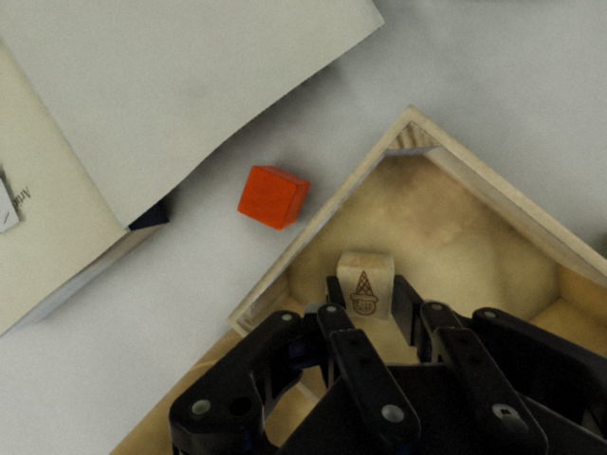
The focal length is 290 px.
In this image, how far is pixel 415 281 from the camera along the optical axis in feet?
0.59

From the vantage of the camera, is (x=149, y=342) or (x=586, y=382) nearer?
(x=586, y=382)

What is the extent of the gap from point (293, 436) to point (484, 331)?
84mm

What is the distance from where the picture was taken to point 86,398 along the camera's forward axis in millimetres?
278

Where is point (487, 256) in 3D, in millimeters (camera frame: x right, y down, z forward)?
(105, 16, 167)

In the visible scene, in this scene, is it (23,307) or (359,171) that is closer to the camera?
(359,171)

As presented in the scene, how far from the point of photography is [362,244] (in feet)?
0.60

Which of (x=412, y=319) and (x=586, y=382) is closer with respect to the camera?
(x=586, y=382)

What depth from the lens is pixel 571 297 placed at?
151 mm

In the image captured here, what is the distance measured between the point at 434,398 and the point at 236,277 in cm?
16.0

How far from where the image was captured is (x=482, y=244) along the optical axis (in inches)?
6.56

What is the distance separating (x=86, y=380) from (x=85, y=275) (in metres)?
0.13

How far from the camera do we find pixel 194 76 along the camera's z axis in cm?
15.2

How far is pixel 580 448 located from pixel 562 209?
13.4cm

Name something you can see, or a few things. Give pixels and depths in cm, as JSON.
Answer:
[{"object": "red block", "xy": [286, 196], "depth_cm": 16.4}, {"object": "wooden picture cube", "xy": [366, 270], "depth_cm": 15.6}]

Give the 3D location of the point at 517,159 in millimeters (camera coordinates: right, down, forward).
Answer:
(115, -37, 158)

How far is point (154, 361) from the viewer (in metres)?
0.25

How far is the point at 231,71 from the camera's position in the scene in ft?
0.48
